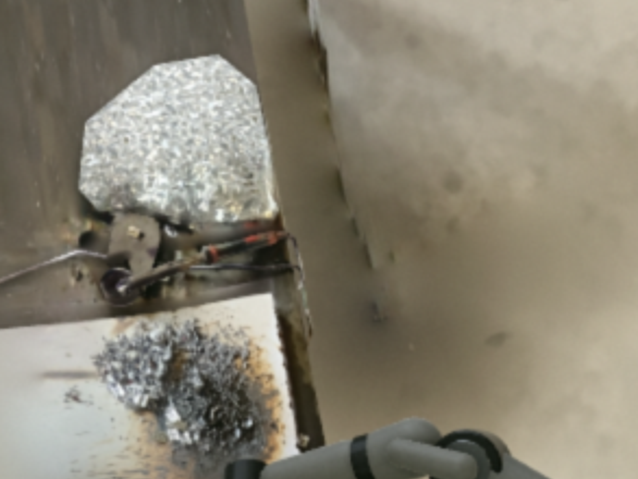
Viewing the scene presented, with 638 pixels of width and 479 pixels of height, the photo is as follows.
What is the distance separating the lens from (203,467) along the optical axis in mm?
1980

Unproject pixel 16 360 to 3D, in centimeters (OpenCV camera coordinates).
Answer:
(-43.1, 17.3, 199.3)

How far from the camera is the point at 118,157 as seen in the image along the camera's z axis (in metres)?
2.154

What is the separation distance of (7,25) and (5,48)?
0.144 feet

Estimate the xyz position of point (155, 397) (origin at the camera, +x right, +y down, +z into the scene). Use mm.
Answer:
(-235, 227, 2001)

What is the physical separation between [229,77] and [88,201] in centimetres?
31.4

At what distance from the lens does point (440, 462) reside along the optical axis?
155.7 cm

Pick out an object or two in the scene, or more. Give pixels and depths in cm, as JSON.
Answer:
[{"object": "silver crinkled octagon", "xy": [207, 118], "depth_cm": 219.9}, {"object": "flat teardrop-shaped plate", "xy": [142, 258], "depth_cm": 211.0}, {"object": "white stained board", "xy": [179, 427], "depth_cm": 199.2}]

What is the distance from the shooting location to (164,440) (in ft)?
6.509

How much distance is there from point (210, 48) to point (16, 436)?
71.7cm

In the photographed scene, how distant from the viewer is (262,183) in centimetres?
217.3

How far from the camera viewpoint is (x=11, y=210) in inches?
83.05

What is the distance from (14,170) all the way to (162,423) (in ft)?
1.514

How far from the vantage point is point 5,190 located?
6.955 feet

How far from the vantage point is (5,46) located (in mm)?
2214
